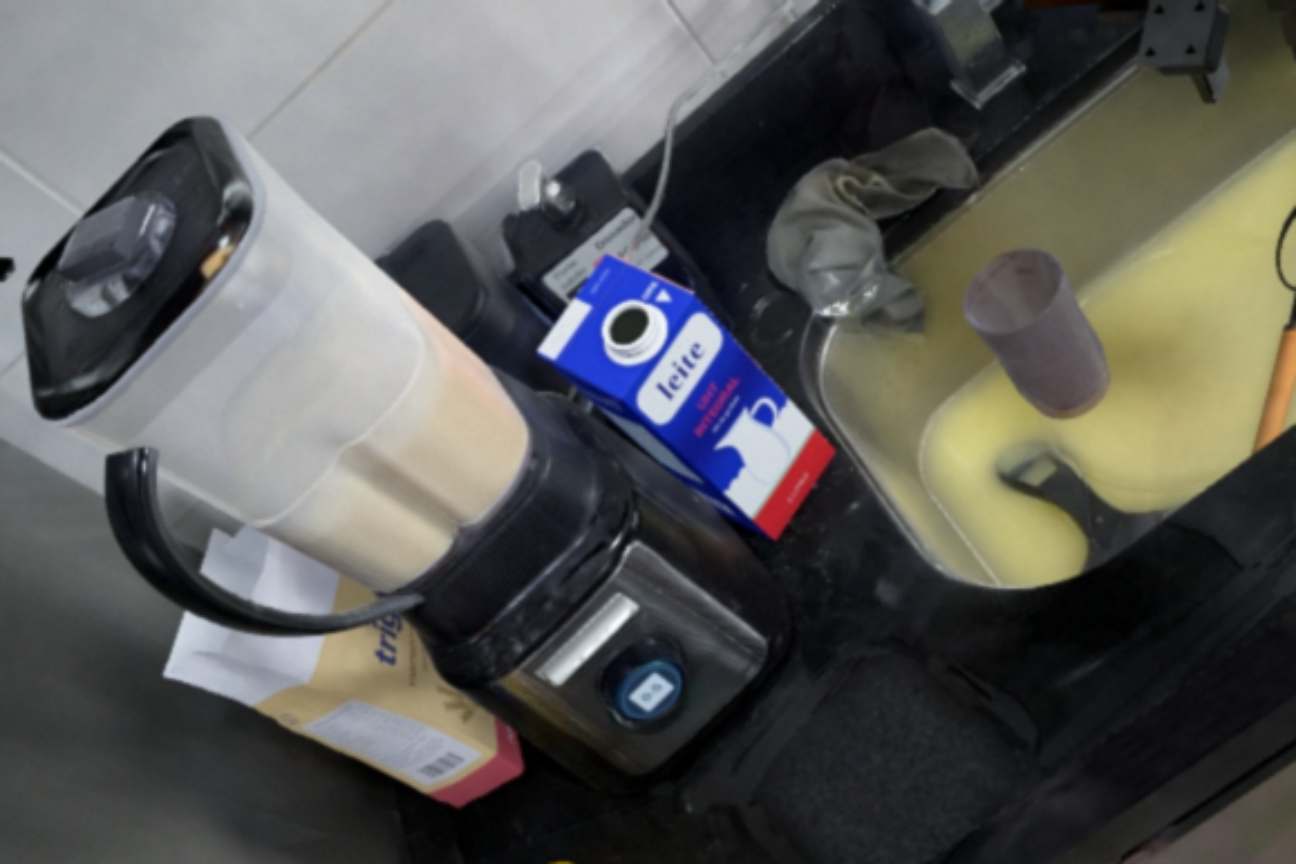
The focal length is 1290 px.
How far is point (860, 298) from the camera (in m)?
0.899
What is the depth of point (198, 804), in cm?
79.0
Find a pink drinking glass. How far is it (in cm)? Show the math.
Pixel: (1028, 343)
Opposite edges: (995, 257), (1077, 416)
Size in the image = √((1077 - 995)² + (416 - 257)²) = 179 px
Actual size ≈ 13.2 cm
Depth = focal length × actual size / size in the image = 1290 × 13.2 / 179 = 95.1 cm
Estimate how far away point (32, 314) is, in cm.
58.9
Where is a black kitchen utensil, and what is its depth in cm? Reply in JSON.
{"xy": [1048, 480], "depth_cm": 92.3}
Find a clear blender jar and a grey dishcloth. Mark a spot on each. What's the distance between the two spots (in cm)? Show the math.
Clear blender jar: at (334, 352), depth ≈ 56.3 cm
Grey dishcloth: at (827, 236), depth ≈ 90.4 cm
Difference across the image ≈ 29.0 cm
Depth difference = 90.4 - 56.3 = 34.1 cm
Distance = √(difference across the image² + depth difference²) = √(29.0² + 34.1²) = 44.8 cm
